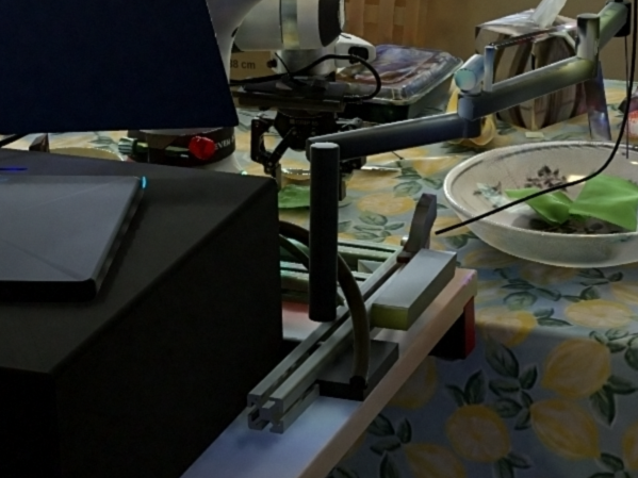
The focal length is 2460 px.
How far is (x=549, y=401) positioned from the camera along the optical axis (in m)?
2.783

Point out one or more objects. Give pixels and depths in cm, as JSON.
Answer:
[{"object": "laptop", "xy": [148, 13], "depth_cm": 238.0}]

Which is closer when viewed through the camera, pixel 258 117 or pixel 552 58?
pixel 258 117

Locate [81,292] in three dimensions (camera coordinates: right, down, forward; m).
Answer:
(-0.209, 0.047, 2.157)

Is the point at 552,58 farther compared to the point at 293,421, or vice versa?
the point at 552,58

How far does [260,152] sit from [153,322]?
0.963 meters

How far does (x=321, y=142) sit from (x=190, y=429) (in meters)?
0.369

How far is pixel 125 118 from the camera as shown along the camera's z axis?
2437mm

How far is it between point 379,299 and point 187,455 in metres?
0.334

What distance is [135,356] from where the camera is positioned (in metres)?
2.179

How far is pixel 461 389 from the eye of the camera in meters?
2.819

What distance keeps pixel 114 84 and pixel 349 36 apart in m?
0.748

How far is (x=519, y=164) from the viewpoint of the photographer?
3.131 metres

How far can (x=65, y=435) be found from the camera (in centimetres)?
206.3

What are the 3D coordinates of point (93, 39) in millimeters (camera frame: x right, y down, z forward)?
(-220, -194, 2395)

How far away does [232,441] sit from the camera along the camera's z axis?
7.802 ft

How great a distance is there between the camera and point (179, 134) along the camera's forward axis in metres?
2.652

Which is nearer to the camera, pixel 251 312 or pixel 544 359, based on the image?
pixel 251 312
